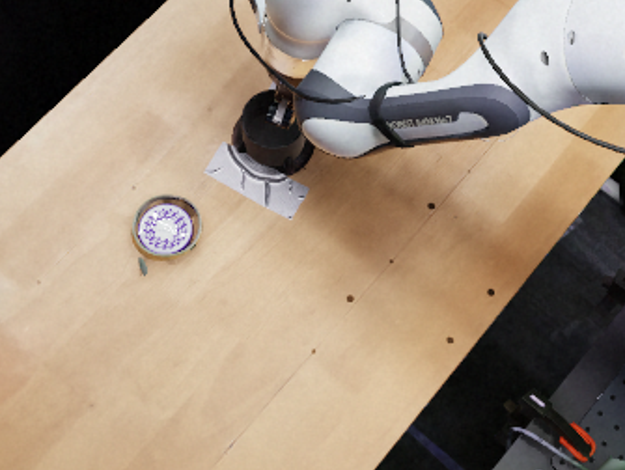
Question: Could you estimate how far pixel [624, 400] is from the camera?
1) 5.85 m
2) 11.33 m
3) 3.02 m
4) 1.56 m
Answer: 4

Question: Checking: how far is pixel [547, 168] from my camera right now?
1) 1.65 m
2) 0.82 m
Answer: 1

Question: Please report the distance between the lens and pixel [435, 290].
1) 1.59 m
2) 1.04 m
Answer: 1

